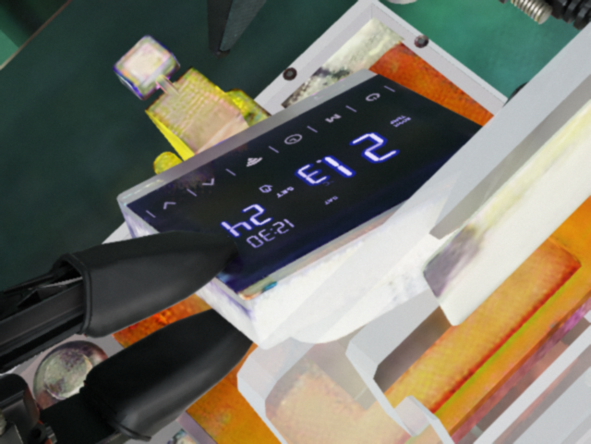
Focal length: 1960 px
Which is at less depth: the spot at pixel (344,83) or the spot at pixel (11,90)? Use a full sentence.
Weighing the spot at pixel (344,83) against the spot at pixel (11,90) for camera distance, the nearer is the spot at pixel (344,83).
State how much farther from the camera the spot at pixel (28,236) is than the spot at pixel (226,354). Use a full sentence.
The extra depth of the spot at pixel (28,236) over the spot at pixel (226,354) is 6.7 inches.
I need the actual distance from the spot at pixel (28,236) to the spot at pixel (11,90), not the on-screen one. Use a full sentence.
Measured in 3D, the distance from the spot at pixel (28,236) to the spot at pixel (11,90) is 2.1 inches.
